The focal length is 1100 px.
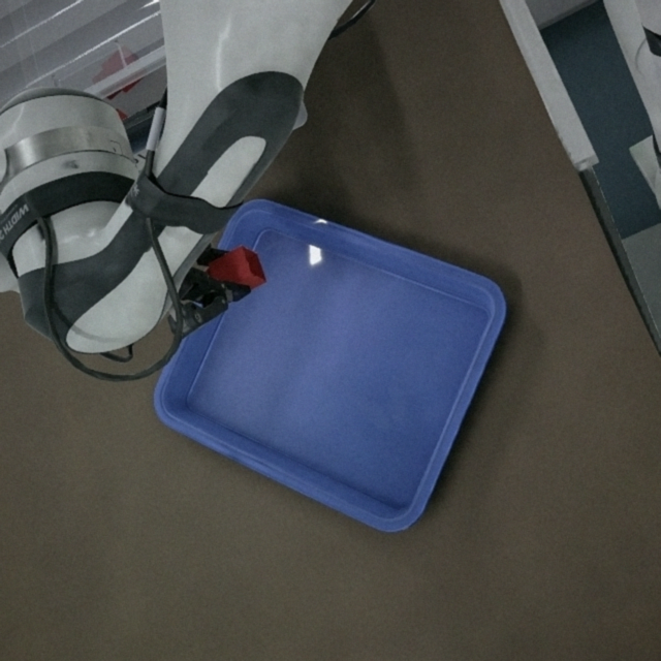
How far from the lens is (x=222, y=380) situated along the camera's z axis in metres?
1.205

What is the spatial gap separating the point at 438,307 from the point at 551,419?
0.162 meters

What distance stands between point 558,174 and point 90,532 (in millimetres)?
640

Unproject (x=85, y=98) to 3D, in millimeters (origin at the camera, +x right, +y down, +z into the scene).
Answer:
(-164, -155, 736)

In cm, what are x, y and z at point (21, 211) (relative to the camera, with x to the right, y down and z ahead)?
(-19.7, -7.6, 70.0)

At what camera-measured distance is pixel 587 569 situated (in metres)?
1.024

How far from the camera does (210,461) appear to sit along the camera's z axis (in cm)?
119.2

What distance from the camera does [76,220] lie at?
2.277 feet

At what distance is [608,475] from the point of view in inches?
40.78

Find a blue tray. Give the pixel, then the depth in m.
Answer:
(359, 395), 1.138 m

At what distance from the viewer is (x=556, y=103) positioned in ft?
3.716

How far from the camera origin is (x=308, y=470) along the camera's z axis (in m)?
1.134

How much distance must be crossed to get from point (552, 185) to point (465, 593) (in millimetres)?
414

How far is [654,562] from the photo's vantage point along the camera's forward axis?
3.286 ft

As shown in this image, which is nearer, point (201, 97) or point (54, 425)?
point (201, 97)

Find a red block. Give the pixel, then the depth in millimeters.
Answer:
(239, 268), 1004 millimeters

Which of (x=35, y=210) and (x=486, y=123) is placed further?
(x=486, y=123)

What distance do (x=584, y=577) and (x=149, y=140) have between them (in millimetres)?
623

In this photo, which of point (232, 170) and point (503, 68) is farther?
point (503, 68)
